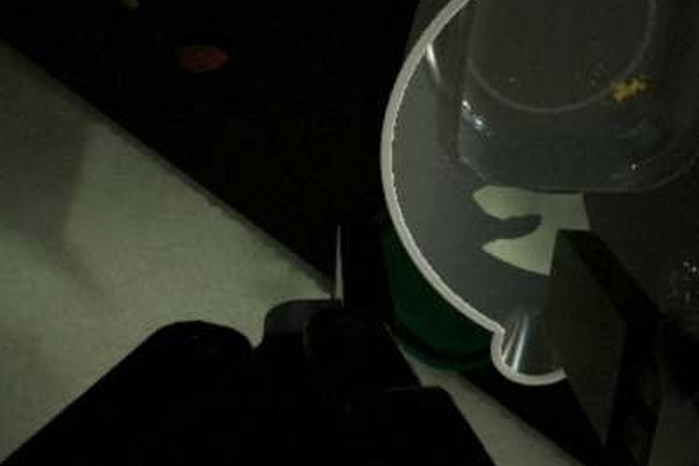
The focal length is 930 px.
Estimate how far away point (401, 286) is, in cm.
39.8
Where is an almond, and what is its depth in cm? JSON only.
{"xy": [202, 56], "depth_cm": 34.8}
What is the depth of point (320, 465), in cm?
12.3
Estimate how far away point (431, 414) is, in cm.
9.7
